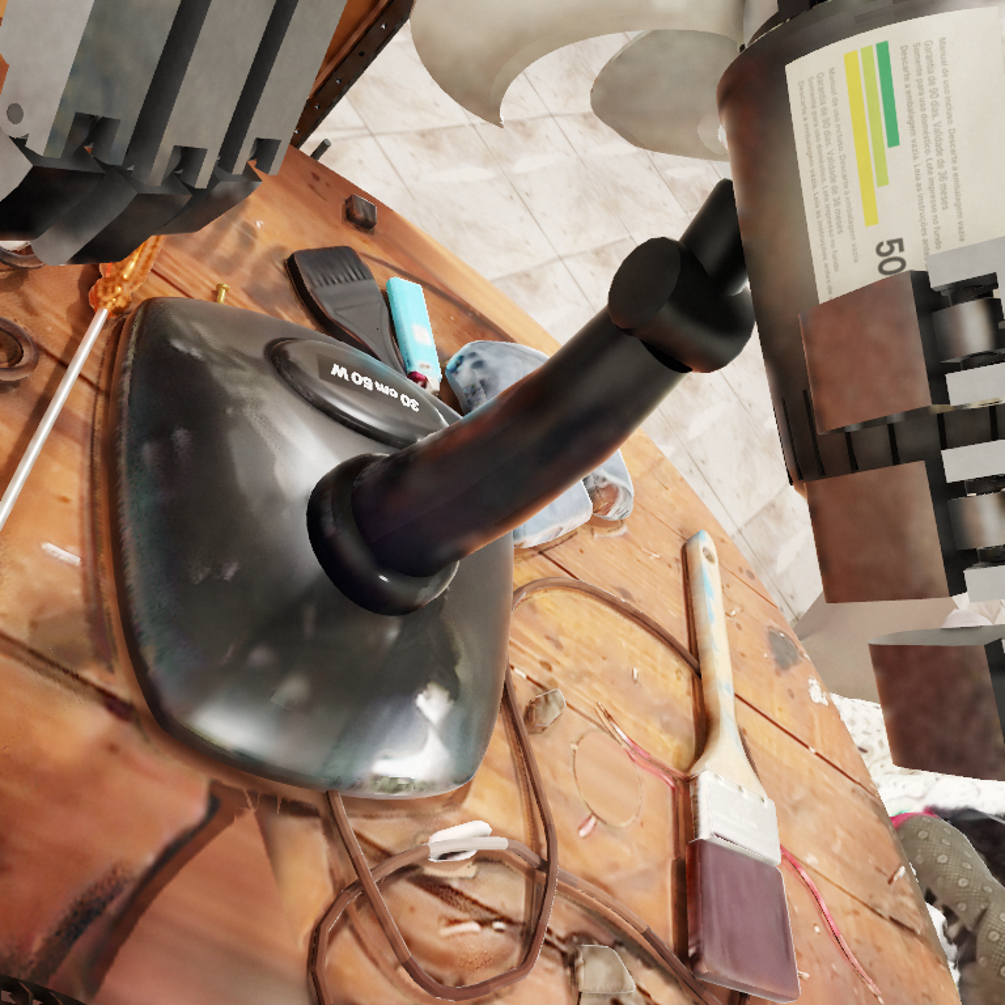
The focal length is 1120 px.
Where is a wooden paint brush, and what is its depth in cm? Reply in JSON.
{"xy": [760, 945], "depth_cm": 58.2}
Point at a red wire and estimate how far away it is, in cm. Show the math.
Position in the image: (846, 948)
Edges: (783, 845), (873, 987)
Apparent size = sqrt((873 - 783)^2 + (987 - 845)^2) = 168 px
True size: about 9.9 cm
Depth = focal length * true size / apparent size = 1120 * 9.9 / 168 = 66.0 cm
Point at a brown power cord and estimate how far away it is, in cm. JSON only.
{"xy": [435, 848], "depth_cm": 48.9}
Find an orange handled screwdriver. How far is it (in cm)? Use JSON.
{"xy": [114, 283], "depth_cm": 49.6}
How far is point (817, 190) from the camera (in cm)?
29.5
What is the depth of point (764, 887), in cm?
60.5
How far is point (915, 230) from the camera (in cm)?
28.0
